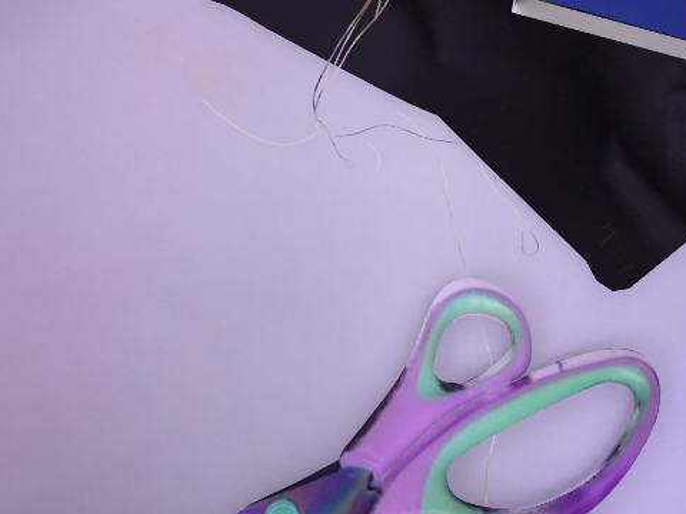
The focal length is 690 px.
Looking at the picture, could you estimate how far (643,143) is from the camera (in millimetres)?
277

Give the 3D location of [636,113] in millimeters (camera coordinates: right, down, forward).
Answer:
(123, -60, 283)

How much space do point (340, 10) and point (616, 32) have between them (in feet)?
0.388

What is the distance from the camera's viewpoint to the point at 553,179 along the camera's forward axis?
267mm

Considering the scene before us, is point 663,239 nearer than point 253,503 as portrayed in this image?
No

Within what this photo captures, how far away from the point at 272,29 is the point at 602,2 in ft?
0.430

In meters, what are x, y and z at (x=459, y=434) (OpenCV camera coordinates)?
(0.037, 0.057, 0.218)

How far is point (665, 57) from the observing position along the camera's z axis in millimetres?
297

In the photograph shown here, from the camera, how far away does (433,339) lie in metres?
0.230

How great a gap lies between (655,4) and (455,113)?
83 millimetres

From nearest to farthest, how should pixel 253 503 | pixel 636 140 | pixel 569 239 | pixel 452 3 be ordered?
pixel 253 503, pixel 569 239, pixel 636 140, pixel 452 3

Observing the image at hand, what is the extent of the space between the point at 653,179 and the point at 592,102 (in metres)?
0.042

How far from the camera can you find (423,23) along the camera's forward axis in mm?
293

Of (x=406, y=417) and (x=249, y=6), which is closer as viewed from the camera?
(x=406, y=417)

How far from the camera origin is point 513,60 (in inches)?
11.38

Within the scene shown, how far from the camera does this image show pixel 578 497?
0.697ft

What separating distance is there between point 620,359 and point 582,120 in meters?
0.103

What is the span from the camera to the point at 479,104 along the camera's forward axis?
10.96 inches

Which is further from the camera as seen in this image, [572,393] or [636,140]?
[636,140]

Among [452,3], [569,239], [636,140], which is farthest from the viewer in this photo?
[452,3]

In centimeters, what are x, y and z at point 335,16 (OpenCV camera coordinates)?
(-0.3, -10.1, 29.1)

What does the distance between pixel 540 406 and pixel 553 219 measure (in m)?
0.074

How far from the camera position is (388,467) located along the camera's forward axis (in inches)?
8.43
